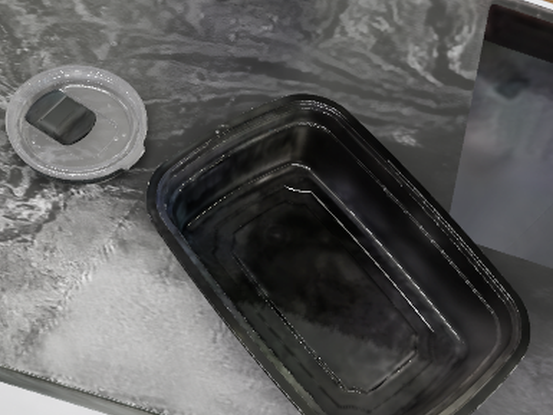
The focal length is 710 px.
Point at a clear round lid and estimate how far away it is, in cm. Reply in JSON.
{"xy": [102, 115], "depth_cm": 47.9}
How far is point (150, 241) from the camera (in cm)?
45.5
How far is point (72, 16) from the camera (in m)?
0.520
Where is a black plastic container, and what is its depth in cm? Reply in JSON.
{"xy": [272, 229], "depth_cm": 47.1}
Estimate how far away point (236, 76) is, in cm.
52.2
